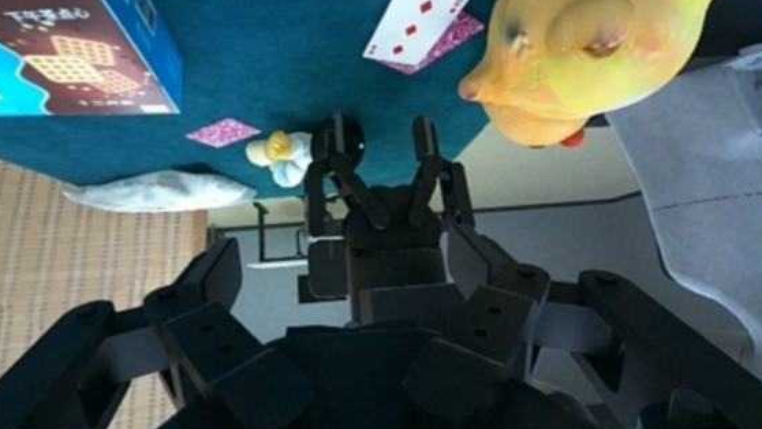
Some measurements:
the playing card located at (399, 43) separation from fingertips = 22.7 centimetres
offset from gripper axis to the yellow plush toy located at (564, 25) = right: 11.0 centimetres, up: 9.5 centimetres
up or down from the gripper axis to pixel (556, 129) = up
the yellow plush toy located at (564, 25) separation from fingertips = 15.3 centimetres
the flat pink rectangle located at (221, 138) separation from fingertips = 39.3 centimetres
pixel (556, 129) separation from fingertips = 24.2 centimetres
